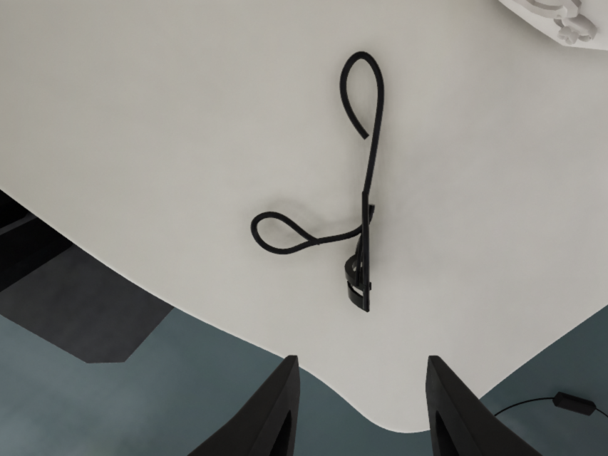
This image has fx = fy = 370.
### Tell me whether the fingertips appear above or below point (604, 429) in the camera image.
The fingertips appear above point (604, 429) in the camera image.

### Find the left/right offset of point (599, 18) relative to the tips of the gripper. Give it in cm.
It comes to 6.2 cm right.

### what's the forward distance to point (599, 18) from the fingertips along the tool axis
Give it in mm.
About 28 mm along the axis.

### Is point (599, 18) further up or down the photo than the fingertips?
In the photo, point (599, 18) appears further up.

